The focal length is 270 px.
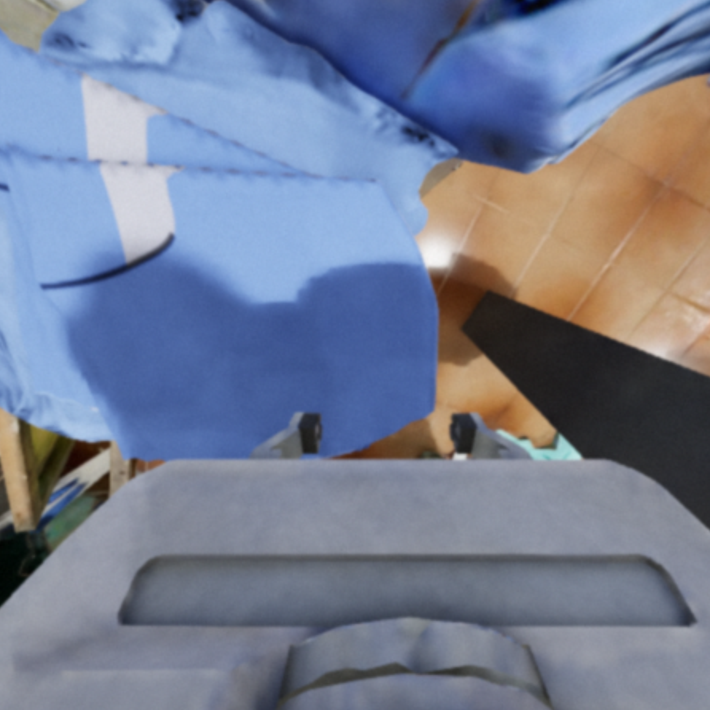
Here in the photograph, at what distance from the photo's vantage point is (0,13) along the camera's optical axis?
25.8cm

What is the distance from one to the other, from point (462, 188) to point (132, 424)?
2.760ft

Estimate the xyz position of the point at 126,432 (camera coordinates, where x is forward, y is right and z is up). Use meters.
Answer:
(0.335, -0.270, -0.094)

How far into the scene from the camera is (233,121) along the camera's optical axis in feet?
0.827

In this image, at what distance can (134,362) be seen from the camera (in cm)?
29.5

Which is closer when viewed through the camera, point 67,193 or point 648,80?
point 648,80

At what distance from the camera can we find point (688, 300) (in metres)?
0.732

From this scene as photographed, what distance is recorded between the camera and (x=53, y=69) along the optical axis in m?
0.219

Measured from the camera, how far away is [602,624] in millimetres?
57

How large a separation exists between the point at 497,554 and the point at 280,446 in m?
0.099

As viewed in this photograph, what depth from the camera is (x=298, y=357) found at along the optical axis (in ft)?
0.888

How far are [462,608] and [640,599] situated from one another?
0.153 feet

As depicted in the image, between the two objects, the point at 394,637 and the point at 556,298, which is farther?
the point at 556,298

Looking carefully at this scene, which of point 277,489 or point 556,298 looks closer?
point 277,489

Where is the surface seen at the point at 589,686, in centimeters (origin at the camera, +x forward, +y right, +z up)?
(4.7, 4.7, -6.7)

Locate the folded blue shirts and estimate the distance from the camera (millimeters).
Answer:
(193, 293), 259 millimeters

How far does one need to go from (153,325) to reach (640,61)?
15.58 inches

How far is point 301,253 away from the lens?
0.764 feet
